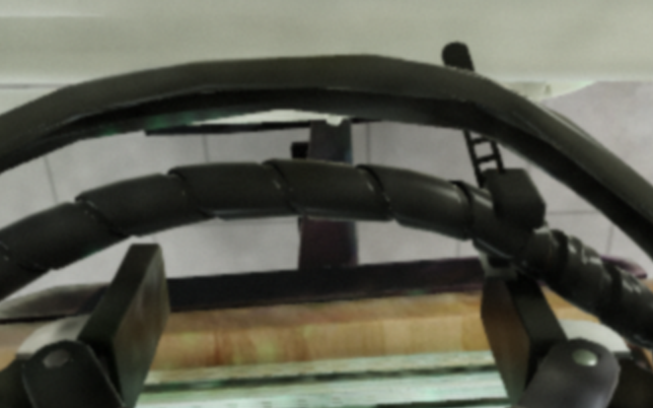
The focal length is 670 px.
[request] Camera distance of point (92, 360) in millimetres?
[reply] 117
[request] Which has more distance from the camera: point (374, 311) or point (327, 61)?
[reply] point (374, 311)
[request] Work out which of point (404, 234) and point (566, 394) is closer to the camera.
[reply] point (566, 394)
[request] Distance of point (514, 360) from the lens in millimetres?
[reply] 136
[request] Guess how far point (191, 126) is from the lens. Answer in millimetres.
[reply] 1097
